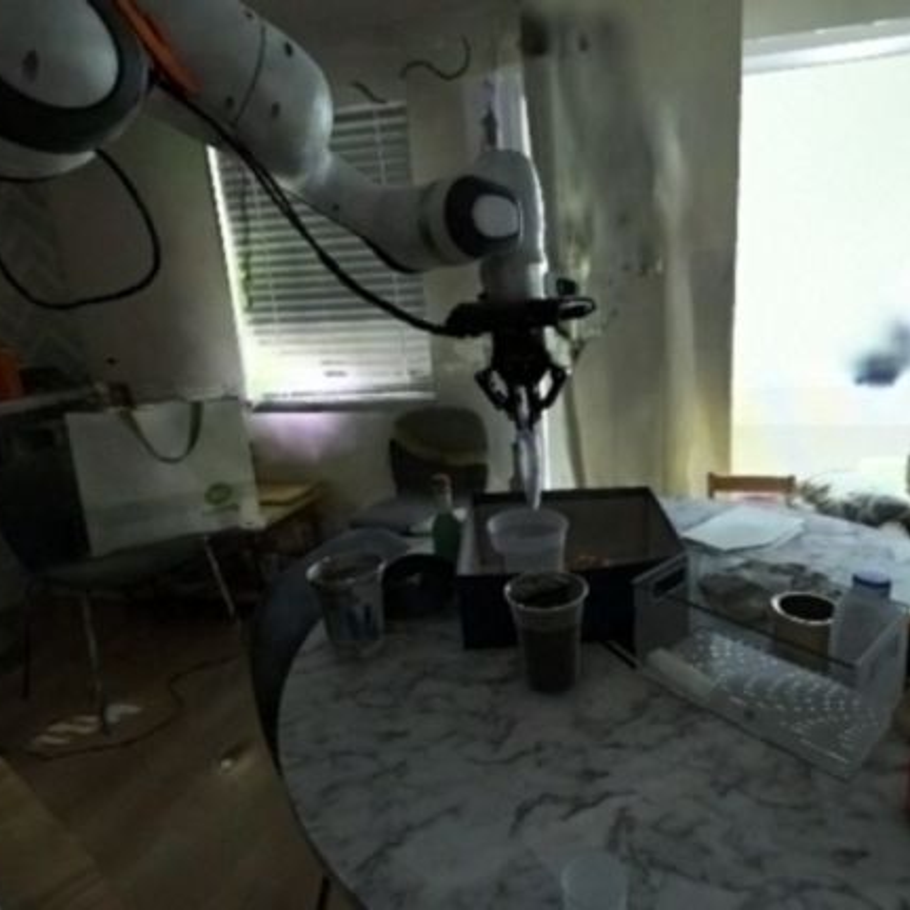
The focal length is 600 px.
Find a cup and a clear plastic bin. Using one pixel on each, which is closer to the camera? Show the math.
Cup: at (359, 603), depth ≈ 77.1 cm
Clear plastic bin: at (734, 630), depth ≈ 61.2 cm
Depths: 61.2 < 77.1
Closer to the camera: clear plastic bin
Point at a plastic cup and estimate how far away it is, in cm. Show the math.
Pixel: (544, 592)
Edge pixels: (545, 571), (545, 694)
Span in pixels = 694 - 571 = 123 px
Actual span ≈ 14.2 cm
Distance from the camera = focal length * actual span / span in pixels = 600 * 14.2 / 123 = 69.3 cm
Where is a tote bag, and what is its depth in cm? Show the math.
Pixel: (173, 477)
Edge pixels: (153, 404), (176, 542)
Span in pixels = sqrt((176 - 153)^2 + (542 - 404)^2) = 140 px
Actual span ≈ 46.1 cm
Distance from the camera = focal length * actual span / span in pixels = 600 * 46.1 / 140 = 197.6 cm
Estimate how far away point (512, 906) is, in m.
0.46
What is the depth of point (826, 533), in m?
1.11
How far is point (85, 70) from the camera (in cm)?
34.6
